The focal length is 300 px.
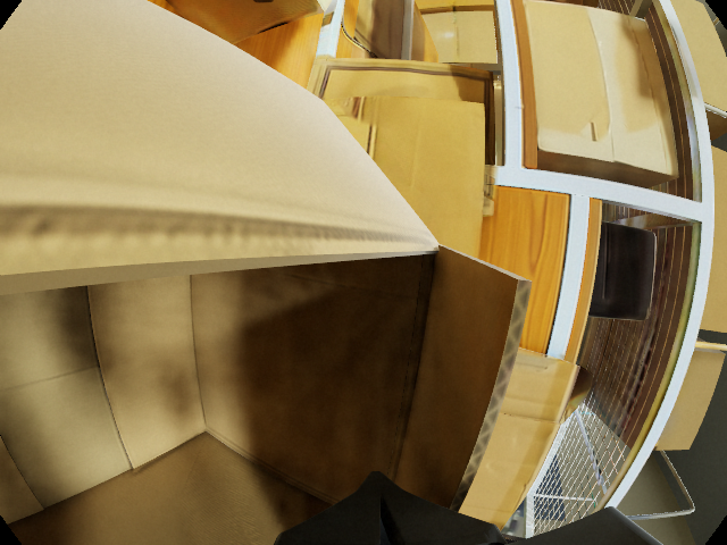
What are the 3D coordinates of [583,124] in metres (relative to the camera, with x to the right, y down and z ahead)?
(0.306, -0.206, 0.305)

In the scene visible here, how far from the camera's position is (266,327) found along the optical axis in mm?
257

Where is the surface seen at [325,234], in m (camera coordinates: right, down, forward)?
(-0.008, -0.008, 0.065)

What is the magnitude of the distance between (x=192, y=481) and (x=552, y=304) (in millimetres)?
479

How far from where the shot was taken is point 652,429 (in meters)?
0.256

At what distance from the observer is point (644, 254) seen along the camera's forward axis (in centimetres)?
32.7

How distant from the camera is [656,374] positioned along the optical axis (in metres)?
0.308

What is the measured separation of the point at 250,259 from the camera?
42mm

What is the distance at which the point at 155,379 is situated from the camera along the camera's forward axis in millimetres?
264

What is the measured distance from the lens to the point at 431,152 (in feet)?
1.159

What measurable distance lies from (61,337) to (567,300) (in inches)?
21.56

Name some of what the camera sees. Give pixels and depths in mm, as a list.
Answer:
- white metal shelf rack [526,243]: 336 mm

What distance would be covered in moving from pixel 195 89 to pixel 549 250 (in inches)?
14.99

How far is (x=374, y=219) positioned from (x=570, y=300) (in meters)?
0.338

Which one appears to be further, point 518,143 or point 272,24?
point 518,143

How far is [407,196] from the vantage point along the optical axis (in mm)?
364

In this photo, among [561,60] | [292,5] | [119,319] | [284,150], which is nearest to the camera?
[284,150]

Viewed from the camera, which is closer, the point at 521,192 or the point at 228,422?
the point at 228,422
